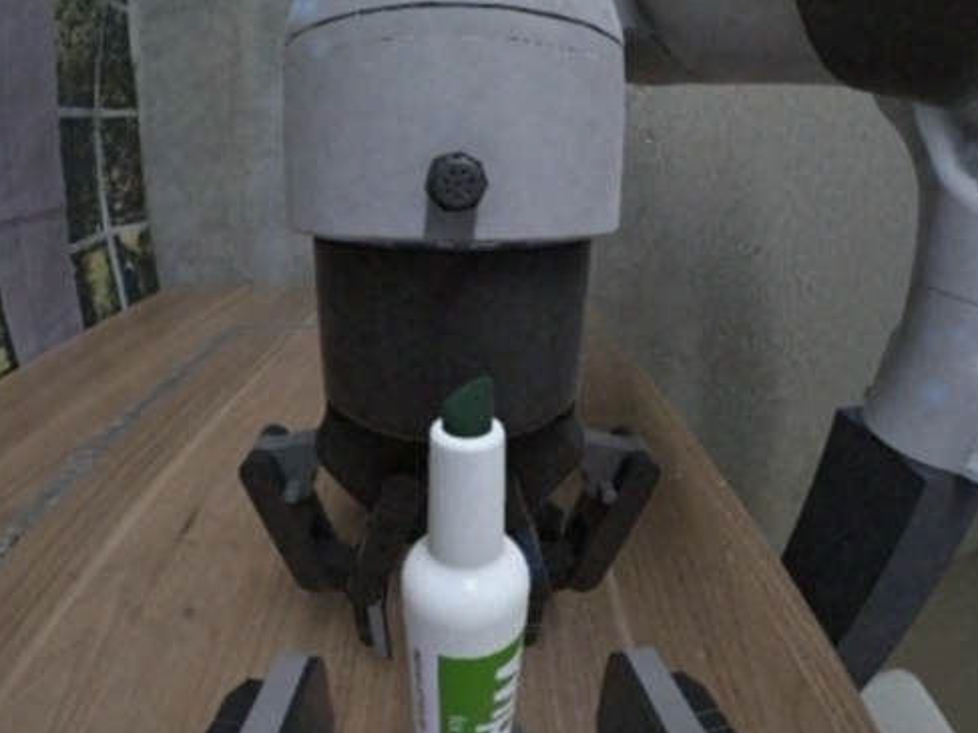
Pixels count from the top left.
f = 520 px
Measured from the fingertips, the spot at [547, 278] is 88 mm away.
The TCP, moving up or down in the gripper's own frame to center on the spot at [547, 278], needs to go 71 mm up.
